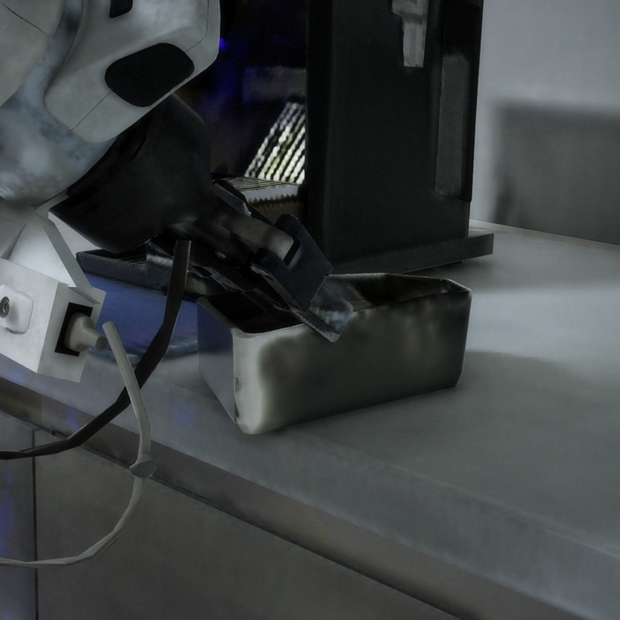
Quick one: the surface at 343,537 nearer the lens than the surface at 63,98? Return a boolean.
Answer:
False
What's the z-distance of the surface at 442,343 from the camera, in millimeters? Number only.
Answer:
688
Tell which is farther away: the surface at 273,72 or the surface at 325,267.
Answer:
surface at 273,72
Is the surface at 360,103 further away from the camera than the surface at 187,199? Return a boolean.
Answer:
True
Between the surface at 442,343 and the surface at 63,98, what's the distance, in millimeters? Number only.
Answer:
292
